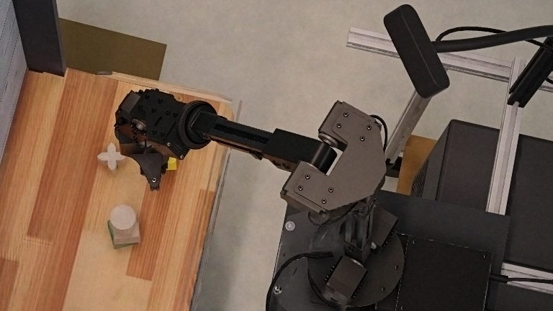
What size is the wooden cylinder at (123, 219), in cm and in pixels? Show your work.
Actual size: about 2.8 cm
Endpoints: (110, 219), (136, 219)
Apparent size = 136 - 110 = 26 px
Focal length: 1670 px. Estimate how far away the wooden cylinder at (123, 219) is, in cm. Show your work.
Distance = focal length * actual size / apparent size = 1670 * 2.8 / 26 = 179.8 cm
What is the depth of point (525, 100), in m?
1.907
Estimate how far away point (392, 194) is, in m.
1.883
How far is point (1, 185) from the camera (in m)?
1.891
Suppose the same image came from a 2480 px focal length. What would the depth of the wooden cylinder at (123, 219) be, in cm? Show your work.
Distance = focal length * actual size / apparent size = 2480 * 2.8 / 26 = 267.1 cm
